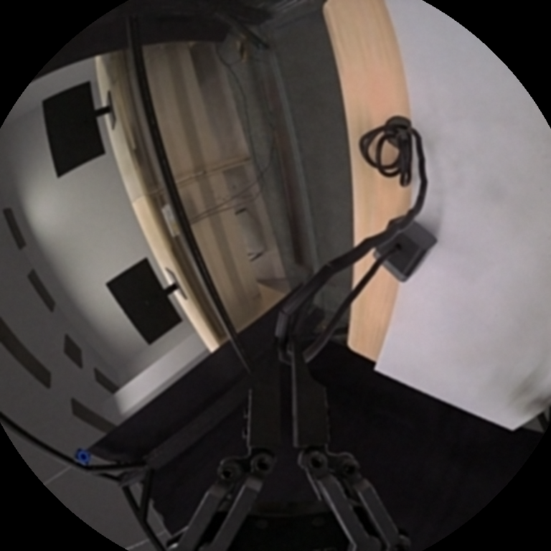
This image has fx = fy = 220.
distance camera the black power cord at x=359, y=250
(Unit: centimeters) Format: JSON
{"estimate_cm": 10.6}
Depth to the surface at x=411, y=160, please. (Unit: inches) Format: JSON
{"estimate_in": 8.8}
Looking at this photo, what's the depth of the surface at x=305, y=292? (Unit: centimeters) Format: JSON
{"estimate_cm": 10.1}
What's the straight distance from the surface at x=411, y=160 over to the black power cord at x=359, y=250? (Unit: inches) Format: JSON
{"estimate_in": 9.3}
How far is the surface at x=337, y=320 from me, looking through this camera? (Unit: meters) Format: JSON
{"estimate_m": 0.178}
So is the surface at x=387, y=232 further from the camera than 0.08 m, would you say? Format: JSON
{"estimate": true}
